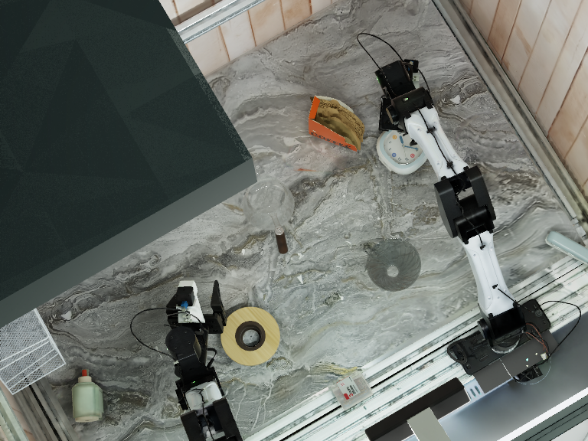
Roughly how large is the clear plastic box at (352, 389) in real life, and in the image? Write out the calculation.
Physical size ~ 6.8 cm
Edge pixels: (337, 398), (366, 381)
Size in the image = sqrt((366 - 337)**2 + (398 - 381)**2) = 34 px
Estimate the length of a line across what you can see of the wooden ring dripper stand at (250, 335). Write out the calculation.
Physical size ~ 12.0 cm
Edge pixels: (239, 363), (262, 309)
Size in the image = sqrt((262 - 239)**2 + (363 - 309)**2) = 59 px
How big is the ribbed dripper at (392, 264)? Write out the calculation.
Physical size ~ 11.0 cm
Edge pixels: (365, 264), (420, 264)
Size in the image = 420 - 365 = 55 px
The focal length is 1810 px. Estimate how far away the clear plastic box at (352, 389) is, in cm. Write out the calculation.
Distance = focal length * physical size / size in the image = 1810 * 6.8 / 34 = 362.0 cm
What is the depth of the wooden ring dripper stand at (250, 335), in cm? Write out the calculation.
Distance = focal length * physical size / size in the image = 1810 * 12.0 / 59 = 368.1 cm
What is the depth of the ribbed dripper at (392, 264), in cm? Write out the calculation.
Distance = focal length * physical size / size in the image = 1810 * 11.0 / 55 = 362.0 cm
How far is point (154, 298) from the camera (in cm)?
371.8
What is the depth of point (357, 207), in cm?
374.6
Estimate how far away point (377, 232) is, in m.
3.734
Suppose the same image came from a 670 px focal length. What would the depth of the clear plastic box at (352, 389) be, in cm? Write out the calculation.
Distance = focal length * physical size / size in the image = 670 * 6.8 / 34 = 134.0 cm
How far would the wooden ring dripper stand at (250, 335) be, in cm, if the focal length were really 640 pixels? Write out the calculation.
Distance = focal length * physical size / size in the image = 640 * 12.0 / 59 = 130.2 cm
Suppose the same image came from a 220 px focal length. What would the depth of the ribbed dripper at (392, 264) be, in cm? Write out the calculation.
Distance = focal length * physical size / size in the image = 220 * 11.0 / 55 = 44.0 cm
